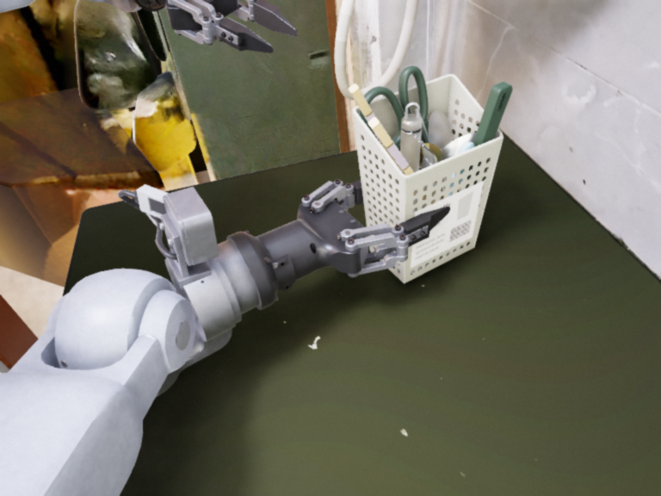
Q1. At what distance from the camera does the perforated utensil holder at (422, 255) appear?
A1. 0.48 m

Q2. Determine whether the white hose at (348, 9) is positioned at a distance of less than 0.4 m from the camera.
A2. no

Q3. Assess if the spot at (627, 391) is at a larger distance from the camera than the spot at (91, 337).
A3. yes

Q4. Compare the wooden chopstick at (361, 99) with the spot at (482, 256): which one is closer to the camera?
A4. the wooden chopstick at (361, 99)

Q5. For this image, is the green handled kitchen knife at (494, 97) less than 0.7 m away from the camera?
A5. yes

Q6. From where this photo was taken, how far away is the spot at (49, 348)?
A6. 0.33 m

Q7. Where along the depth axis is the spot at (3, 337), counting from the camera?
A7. 1.16 m

